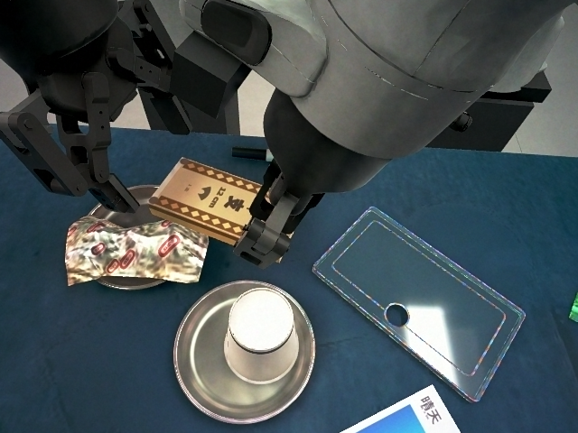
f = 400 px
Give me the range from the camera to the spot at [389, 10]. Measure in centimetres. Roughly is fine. 13
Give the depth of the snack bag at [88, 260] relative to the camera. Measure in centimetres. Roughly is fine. 40
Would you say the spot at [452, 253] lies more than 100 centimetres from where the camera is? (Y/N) N
